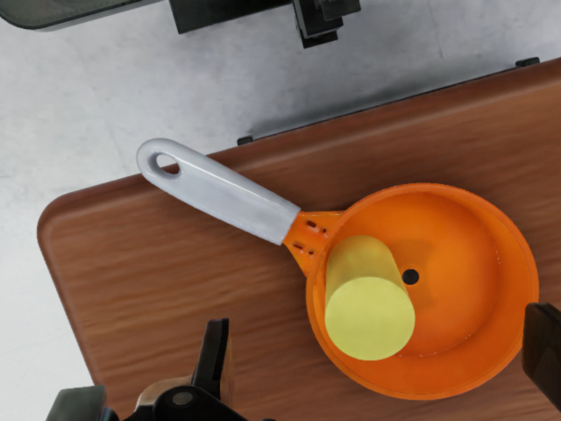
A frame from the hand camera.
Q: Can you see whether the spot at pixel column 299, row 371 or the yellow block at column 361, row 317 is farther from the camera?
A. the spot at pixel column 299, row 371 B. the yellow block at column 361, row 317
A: A.
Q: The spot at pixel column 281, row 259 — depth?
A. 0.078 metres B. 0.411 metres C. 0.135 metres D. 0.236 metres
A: D.
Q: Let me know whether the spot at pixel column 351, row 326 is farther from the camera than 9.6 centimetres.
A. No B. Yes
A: B.
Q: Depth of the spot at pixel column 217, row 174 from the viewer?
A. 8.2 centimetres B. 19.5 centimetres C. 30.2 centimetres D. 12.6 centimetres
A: B.
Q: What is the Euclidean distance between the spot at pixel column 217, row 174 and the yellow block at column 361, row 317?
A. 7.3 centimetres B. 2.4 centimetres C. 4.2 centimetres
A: A.
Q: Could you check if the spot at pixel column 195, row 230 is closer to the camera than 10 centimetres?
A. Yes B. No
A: B.
